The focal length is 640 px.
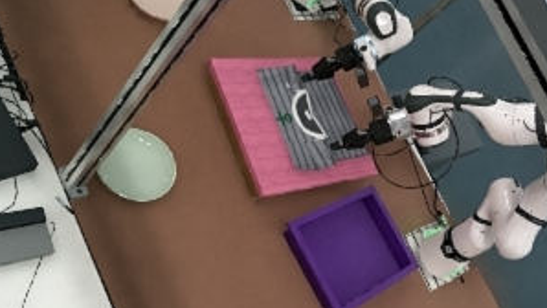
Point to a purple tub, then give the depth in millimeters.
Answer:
[347, 266], 1874 millimeters

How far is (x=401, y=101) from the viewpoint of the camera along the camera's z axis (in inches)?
100.63

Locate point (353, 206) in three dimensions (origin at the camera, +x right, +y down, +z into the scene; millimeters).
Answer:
(250, 163, 1994)

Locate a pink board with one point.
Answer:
(228, 85)

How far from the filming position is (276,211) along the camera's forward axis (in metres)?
1.841

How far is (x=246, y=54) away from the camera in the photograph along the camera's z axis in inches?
81.25

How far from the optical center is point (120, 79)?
1.784 meters

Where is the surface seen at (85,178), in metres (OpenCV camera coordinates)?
(-0.411, 0.056, 1.541)

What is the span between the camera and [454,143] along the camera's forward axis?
8.666 ft

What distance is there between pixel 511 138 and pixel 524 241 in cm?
32.7

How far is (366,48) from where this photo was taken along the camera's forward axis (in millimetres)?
1866

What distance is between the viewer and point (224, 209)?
1759 mm

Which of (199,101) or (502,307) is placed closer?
(199,101)

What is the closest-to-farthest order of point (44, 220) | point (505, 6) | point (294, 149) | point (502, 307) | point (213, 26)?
1. point (505, 6)
2. point (44, 220)
3. point (294, 149)
4. point (213, 26)
5. point (502, 307)

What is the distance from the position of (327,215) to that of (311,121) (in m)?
0.283

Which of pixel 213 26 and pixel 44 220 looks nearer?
pixel 44 220

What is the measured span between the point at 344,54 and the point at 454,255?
0.706 meters

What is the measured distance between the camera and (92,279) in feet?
4.959

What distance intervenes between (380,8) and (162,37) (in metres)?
0.874
